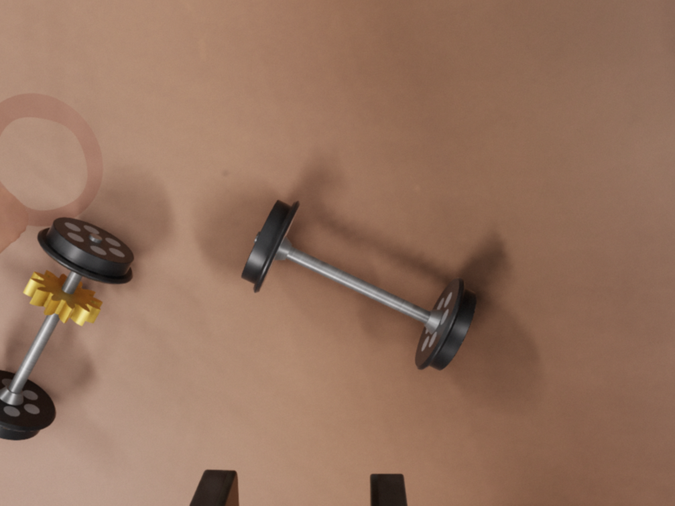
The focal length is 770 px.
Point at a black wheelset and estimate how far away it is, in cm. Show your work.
Location: (270, 242)
Opposite edges: (256, 237), (465, 335)
Size in pixels = sqrt((465 - 256)^2 + (335 - 237)^2) = 231 px
Real size ≈ 11.7 cm
Distance from the camera = focal length * real size / size in pixels = 770 * 11.7 / 231 = 39.0 cm
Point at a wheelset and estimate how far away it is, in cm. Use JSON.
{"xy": [85, 249], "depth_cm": 39.3}
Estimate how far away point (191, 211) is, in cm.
43.6
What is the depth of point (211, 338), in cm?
44.9
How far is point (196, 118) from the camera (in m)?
0.43
